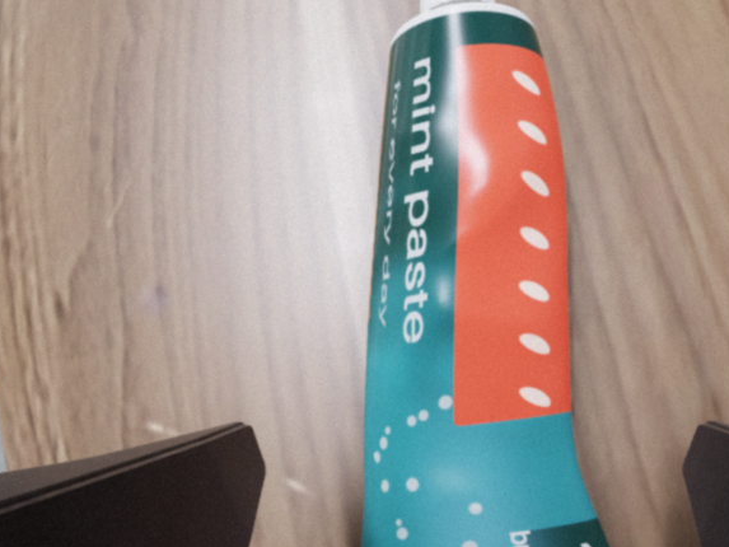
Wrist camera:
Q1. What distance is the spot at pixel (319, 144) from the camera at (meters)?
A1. 0.159

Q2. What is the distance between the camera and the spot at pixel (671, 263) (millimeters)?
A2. 143

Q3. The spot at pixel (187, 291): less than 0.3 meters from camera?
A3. Yes.

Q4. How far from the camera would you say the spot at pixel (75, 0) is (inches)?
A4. 7.0

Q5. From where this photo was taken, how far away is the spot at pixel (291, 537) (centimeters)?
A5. 14.7

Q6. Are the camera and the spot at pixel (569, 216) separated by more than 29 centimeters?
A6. No.

